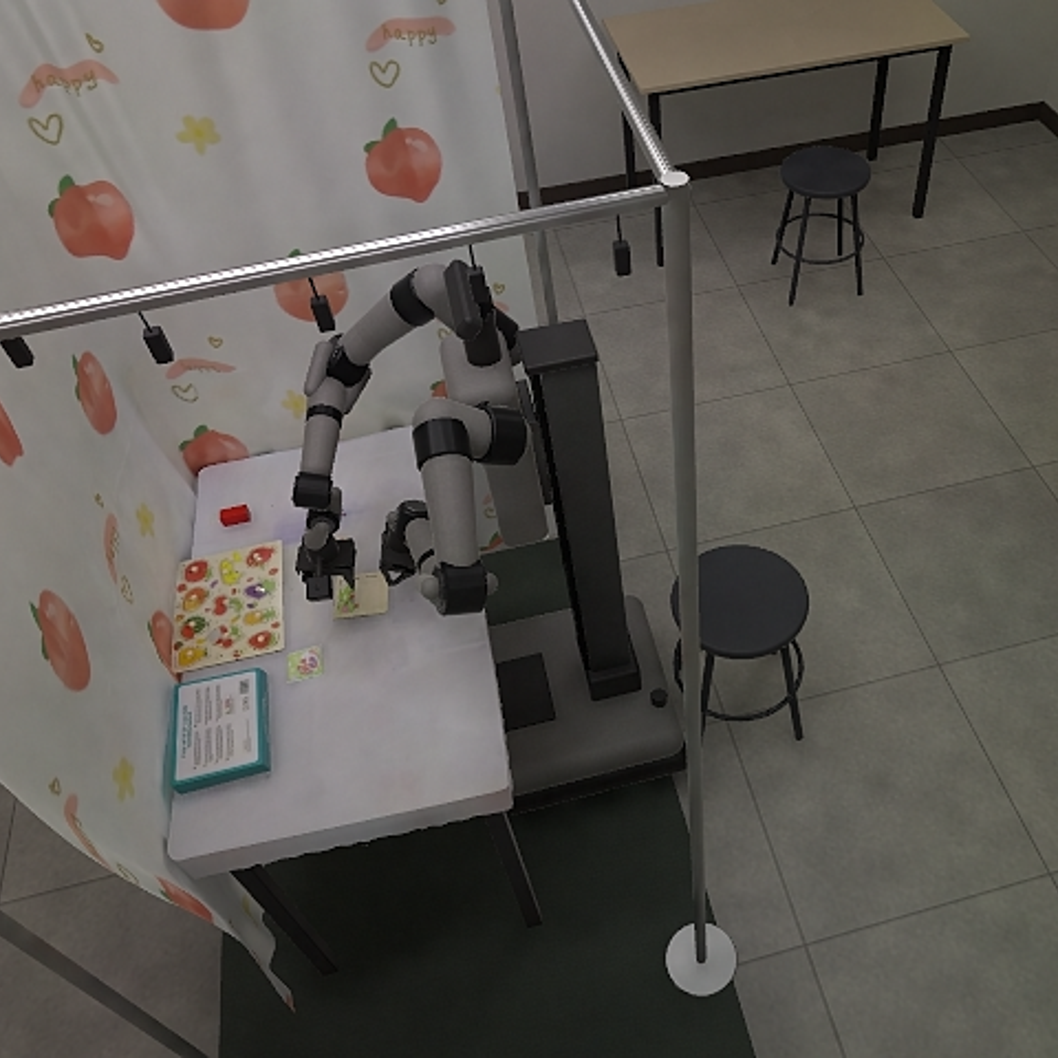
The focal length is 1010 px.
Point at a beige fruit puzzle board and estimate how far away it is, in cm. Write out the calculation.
Location: (278, 598)
Endpoints: (174, 619), (284, 594)
Apparent size = √((284 - 174)² + (619 - 594)²) = 113 px
Actual size ≈ 21.3 cm
Depth = focal length · actual size / apparent size = 1010 · 21.3 / 113 = 190.4 cm
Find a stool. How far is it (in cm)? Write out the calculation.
Location: (759, 605)
Endpoints: (753, 547), (753, 720)
Apparent size = 720 - 547 = 173 px
Actual size ≈ 41.9 cm
Depth = focal length · actual size / apparent size = 1010 · 41.9 / 173 = 244.6 cm
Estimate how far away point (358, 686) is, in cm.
188.7
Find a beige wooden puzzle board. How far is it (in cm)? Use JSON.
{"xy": [375, 591], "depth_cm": 203.0}
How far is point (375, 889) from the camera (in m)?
2.39
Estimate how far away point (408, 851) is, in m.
2.44
